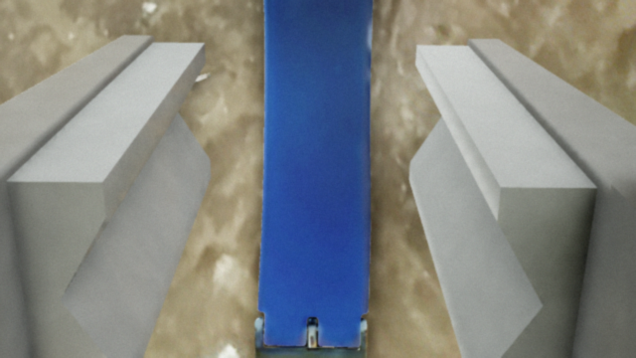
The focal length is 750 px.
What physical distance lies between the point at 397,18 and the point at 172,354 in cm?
6.8

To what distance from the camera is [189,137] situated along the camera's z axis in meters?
0.113

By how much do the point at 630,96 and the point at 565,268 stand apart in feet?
0.255

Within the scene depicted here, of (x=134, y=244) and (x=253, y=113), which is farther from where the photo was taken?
(x=253, y=113)

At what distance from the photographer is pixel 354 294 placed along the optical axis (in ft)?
0.391

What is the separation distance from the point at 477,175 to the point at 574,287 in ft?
0.041

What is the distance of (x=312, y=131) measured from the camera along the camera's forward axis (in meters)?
0.124

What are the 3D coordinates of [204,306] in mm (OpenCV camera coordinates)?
(-18, 21, 122)

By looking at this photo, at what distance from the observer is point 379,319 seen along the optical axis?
12.2 cm

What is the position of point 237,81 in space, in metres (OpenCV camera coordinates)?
(-0.014, -0.017, 0.128)

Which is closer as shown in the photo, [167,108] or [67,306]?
[67,306]

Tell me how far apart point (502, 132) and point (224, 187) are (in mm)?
64

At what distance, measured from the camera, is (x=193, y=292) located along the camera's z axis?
0.403ft

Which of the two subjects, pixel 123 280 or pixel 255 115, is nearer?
pixel 123 280

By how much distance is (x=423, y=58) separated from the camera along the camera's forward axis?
0.335 ft

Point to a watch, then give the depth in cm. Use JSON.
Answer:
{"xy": [316, 92], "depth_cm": 12.5}

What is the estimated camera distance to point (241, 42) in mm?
129

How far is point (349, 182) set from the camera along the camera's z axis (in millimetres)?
123
